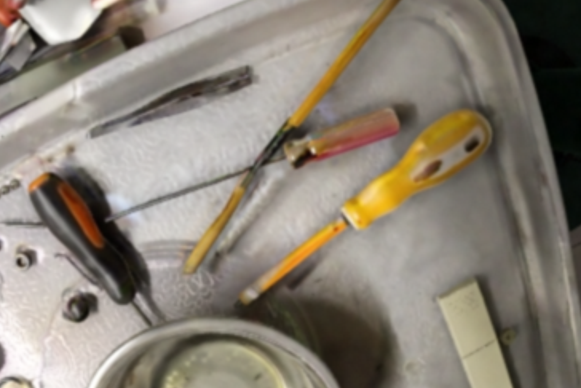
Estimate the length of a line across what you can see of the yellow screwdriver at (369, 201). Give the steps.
Real span ≈ 15.6 cm
Endpoints: (239, 295), (484, 119)
Apparent span = sqrt((484 - 239)^2 + (295 - 119)^2) = 302 px
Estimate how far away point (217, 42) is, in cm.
23.0
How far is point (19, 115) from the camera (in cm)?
22.5
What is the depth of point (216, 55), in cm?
24.0
